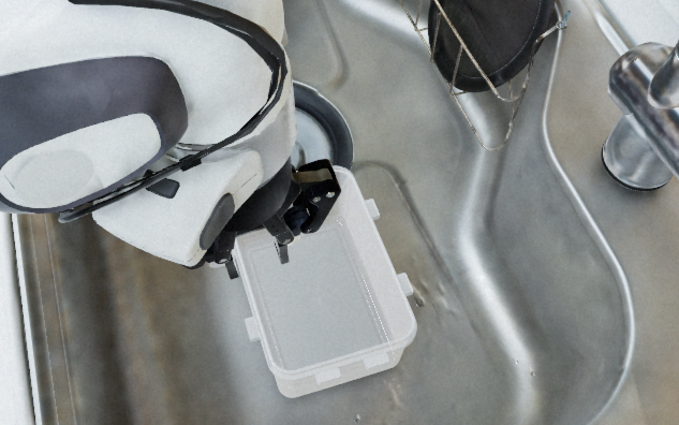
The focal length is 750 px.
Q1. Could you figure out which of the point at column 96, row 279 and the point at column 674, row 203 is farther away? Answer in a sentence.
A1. The point at column 96, row 279 is farther.

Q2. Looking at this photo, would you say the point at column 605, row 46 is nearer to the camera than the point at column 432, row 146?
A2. yes

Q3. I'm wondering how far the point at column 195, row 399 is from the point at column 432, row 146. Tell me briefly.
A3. About 13.8 inches apart.

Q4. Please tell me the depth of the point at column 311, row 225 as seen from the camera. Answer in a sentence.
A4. I'd estimate 21.5 inches.

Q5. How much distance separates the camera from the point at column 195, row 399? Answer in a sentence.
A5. It's 25.4 inches away.

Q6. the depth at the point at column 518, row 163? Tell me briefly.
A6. Around 25.5 inches.

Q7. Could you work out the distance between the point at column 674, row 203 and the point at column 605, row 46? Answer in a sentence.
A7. I'd say 5.8 inches.

